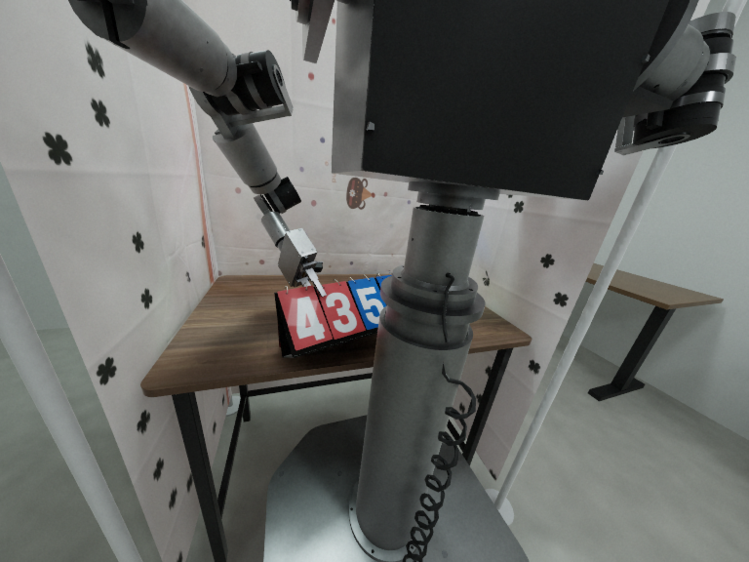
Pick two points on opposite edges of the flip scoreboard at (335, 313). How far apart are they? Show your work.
True size ≈ 15.2 cm
Opposite edges: (332, 283), (339, 344)
Apparent size = √((339 - 332)² + (344 - 283)²) = 61 px
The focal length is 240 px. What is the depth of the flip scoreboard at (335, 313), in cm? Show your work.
Distance from the camera = focal length · true size / apparent size = 240 · 15.2 / 61 = 59.8 cm
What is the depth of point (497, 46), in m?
0.215
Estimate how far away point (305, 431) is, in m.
1.171
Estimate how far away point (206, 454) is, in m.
0.602
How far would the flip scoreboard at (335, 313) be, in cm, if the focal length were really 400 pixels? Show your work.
Distance from the camera = focal length · true size / apparent size = 400 · 15.2 / 61 = 99.7 cm
